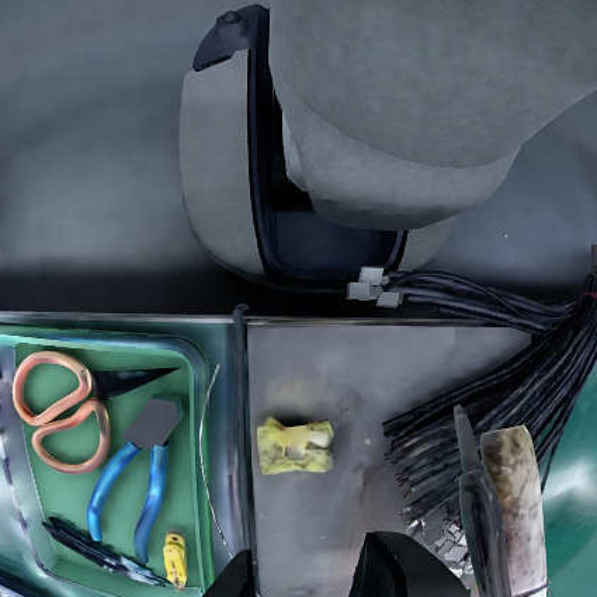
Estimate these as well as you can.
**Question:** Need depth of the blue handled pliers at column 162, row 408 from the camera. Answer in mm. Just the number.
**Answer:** 173

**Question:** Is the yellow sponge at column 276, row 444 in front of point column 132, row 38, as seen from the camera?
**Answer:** Yep.

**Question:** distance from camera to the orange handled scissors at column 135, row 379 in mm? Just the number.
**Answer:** 179

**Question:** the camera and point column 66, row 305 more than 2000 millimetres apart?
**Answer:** Nope.

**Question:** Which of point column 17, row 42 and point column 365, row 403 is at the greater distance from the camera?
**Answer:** point column 17, row 42

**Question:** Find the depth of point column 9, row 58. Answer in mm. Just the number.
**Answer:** 825

